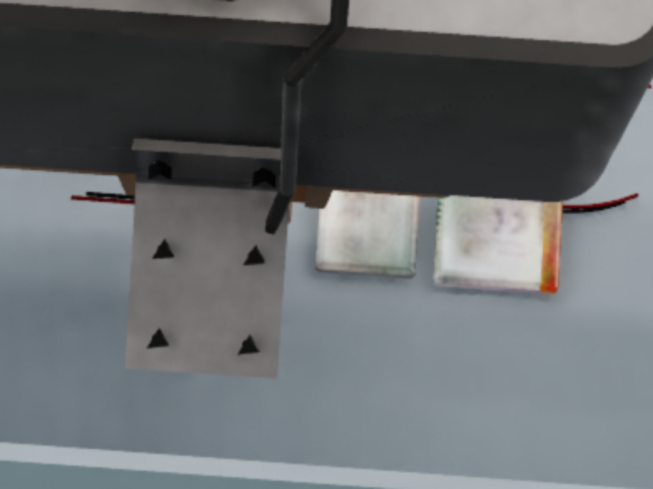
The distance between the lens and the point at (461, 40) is 454 millimetres.
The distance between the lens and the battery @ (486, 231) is 651 millimetres.
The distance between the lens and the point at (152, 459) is 504 millimetres.
